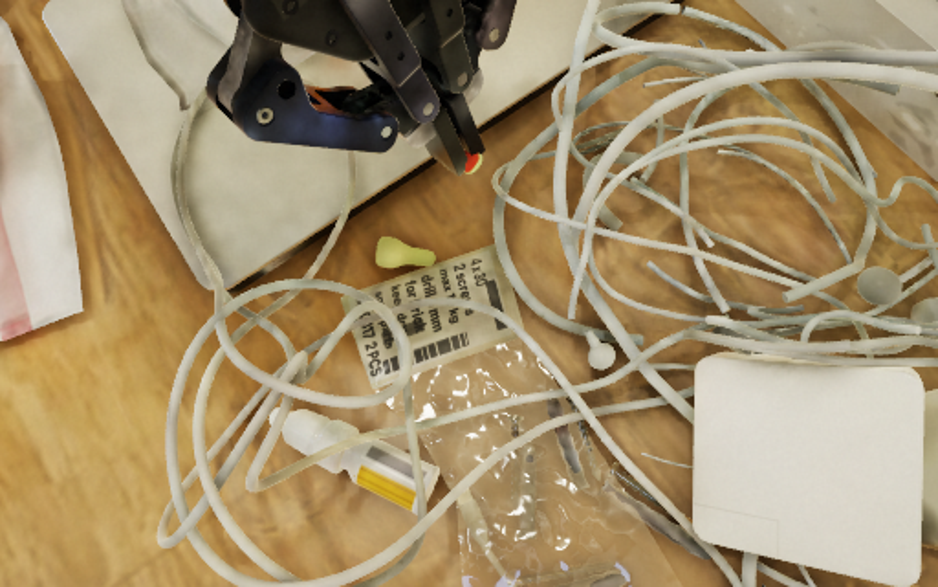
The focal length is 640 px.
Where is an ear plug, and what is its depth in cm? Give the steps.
Position in the image: (392, 254)
Endpoints: (376, 252), (431, 252)
Apparent size = 431 − 376 = 55 px
True size ≈ 2.6 cm
Depth = focal length × true size ÷ apparent size = 640 × 2.6 ÷ 55 = 30.3 cm
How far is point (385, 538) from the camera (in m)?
0.269
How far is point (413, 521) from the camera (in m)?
0.271
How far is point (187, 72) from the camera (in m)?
0.335
